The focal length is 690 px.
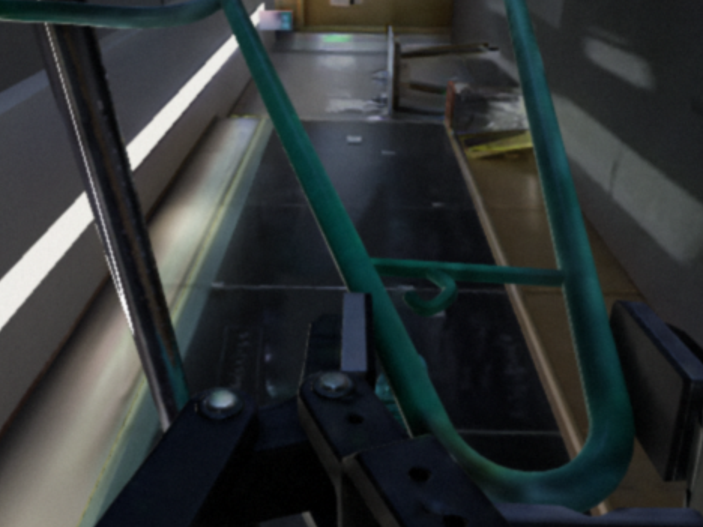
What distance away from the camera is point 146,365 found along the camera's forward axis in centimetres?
45.6

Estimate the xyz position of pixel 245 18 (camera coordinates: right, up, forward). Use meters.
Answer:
(-0.039, 0.091, 0.252)

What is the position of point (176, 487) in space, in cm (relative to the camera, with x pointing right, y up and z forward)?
(-2.3, -3.0, 9.4)

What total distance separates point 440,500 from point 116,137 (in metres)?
0.292

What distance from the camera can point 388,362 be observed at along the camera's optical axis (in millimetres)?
152

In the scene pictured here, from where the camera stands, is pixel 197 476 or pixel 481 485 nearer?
pixel 197 476

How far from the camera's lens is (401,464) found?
91mm

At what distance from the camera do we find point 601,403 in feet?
0.477

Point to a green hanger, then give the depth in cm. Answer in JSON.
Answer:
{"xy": [582, 296], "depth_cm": 16.4}

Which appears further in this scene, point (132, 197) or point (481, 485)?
point (132, 197)

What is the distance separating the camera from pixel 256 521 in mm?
115

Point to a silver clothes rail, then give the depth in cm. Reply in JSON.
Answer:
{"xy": [101, 146], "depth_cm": 32.9}

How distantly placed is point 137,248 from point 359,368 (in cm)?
28.3

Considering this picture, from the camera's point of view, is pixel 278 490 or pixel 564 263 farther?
pixel 564 263

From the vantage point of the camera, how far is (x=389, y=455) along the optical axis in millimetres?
93

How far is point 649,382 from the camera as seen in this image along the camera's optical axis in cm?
13.9

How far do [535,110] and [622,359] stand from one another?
3.74 inches

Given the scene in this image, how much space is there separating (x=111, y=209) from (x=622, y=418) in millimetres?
285

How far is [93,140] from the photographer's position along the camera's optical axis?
1.068ft
